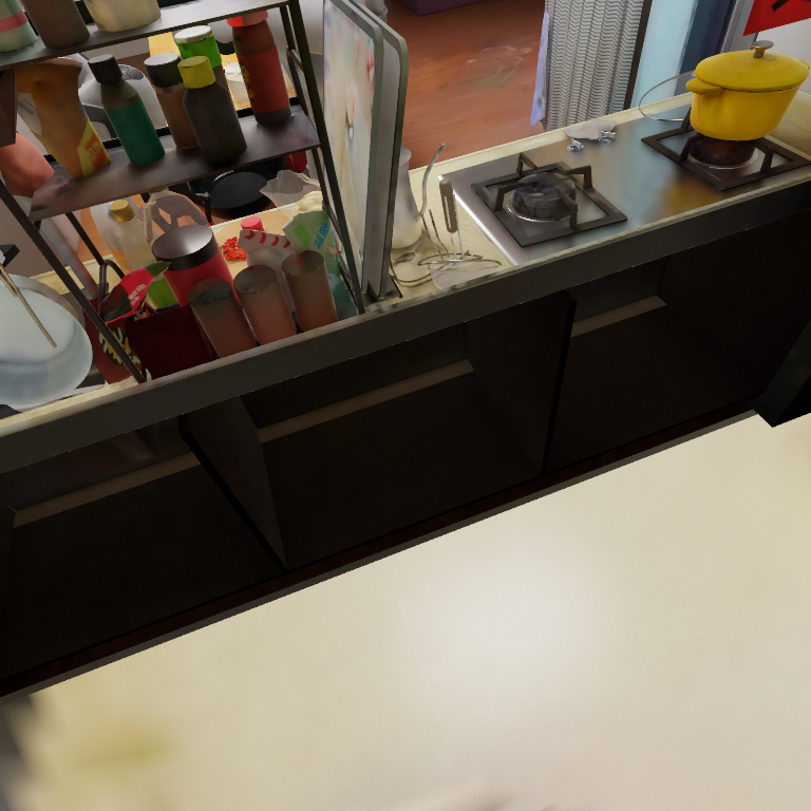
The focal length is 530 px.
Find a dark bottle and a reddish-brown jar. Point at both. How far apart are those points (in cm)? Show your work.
Dark bottle: at (218, 124), depth ~ 66.8 cm
Reddish-brown jar: at (307, 302), depth ~ 89.3 cm
Gap across the image ~ 19.6 cm
Depth gap = 89.3 - 66.8 = 22.5 cm
Distance = sqrt(gap across the image**2 + depth gap**2) = sqrt(19.6**2 + 22.5**2) = 29.8 cm
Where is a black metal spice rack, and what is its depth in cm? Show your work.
Pixel: (156, 174)
Opposite edges: (20, 224), (324, 116)
Size in pixels = sqrt((324 - 20)**2 + (224 - 116)**2) = 323 px
Physical size ~ 40.4 cm
Distance = focal length * physical size / size in pixels = 530 * 40.4 / 323 = 66.3 cm
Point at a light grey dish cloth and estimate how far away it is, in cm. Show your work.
Pixel: (591, 130)
Opposite edges: (565, 129), (612, 129)
Size in pixels = 612 - 565 = 47 px
Physical size ~ 11.8 cm
Distance = focal length * physical size / size in pixels = 530 * 11.8 / 47 = 133.1 cm
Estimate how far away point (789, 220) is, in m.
1.41
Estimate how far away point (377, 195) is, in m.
0.84
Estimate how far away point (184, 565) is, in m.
1.51
